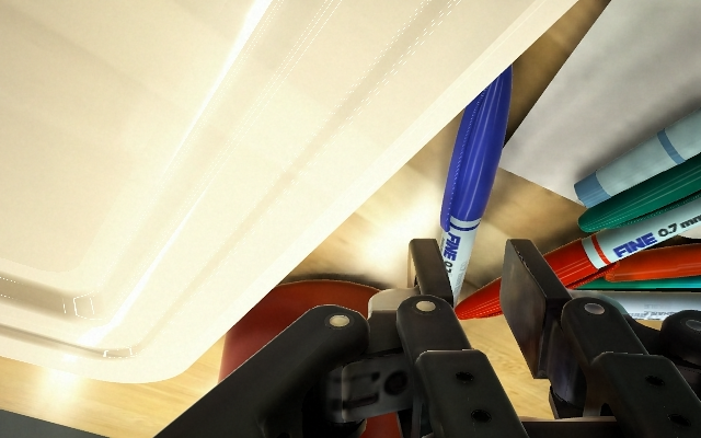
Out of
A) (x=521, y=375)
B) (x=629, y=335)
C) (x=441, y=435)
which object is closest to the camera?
(x=441, y=435)

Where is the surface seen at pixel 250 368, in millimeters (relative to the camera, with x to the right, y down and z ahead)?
(-17, 26, 100)

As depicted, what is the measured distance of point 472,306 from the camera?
8.16 inches

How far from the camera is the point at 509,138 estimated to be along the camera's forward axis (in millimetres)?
163

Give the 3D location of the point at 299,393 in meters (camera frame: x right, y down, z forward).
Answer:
(-0.009, 0.030, 0.099)

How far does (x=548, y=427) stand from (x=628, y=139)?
9.8 centimetres

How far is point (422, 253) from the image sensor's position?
15.2 centimetres

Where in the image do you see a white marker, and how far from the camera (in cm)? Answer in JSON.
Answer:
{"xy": [669, 148], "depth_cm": 14.9}

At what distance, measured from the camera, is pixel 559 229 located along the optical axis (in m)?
0.19

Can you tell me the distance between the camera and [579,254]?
185mm

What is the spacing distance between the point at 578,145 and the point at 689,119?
0.088ft

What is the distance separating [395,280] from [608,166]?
0.09 metres

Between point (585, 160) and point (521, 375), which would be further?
point (521, 375)

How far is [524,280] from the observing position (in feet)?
0.48

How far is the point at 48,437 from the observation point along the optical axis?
1.48 m

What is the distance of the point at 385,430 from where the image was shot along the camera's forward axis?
0.598 feet

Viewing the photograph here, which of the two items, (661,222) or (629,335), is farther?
(661,222)

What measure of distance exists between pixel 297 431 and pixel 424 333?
0.03m
